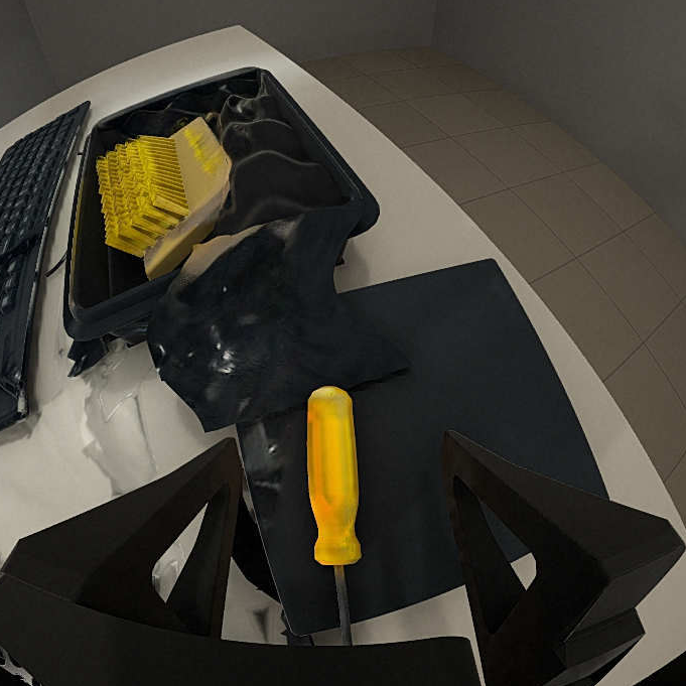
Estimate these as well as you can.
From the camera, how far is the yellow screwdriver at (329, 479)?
~11.7 centimeters
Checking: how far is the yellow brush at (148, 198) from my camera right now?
~19.3 centimeters
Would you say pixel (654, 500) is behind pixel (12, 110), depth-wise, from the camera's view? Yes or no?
No
